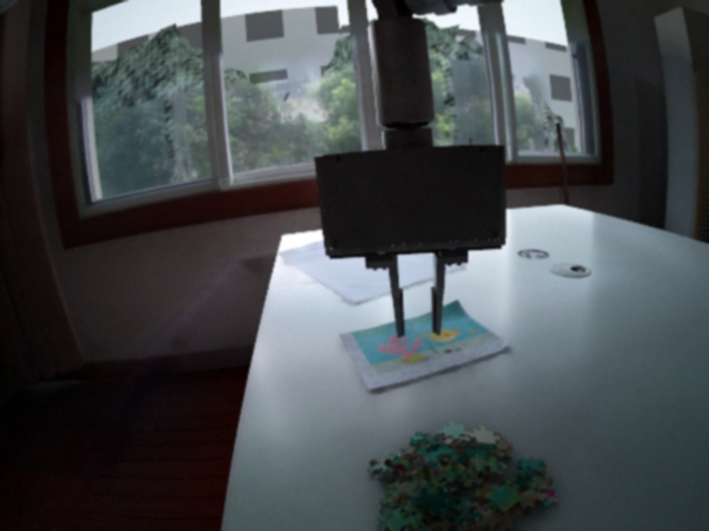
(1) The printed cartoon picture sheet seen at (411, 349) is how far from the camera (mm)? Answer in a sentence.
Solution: The scene depth at the printed cartoon picture sheet seen at (411, 349) is 334 mm.
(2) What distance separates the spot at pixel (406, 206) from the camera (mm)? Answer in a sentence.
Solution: The spot at pixel (406, 206) is at a depth of 279 mm.
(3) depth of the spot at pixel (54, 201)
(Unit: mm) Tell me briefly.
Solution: The spot at pixel (54, 201) sits 1300 mm from the camera.
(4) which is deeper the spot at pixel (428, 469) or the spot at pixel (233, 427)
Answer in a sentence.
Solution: Between the spot at pixel (428, 469) and the spot at pixel (233, 427), the one lying at greater depth is the spot at pixel (233, 427).
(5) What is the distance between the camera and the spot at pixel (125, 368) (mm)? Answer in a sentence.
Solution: The range from the camera to the spot at pixel (125, 368) is 1587 mm.
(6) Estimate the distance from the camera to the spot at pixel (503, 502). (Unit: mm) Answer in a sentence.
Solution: Measured from the camera, the spot at pixel (503, 502) is 150 mm away.
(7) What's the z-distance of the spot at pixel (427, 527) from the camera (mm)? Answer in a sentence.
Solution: From where the picture was taken, the spot at pixel (427, 527) is about 149 mm away.
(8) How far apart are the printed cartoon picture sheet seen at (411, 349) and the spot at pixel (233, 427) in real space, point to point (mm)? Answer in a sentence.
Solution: From the printed cartoon picture sheet seen at (411, 349) to the spot at pixel (233, 427) it is 1201 mm.
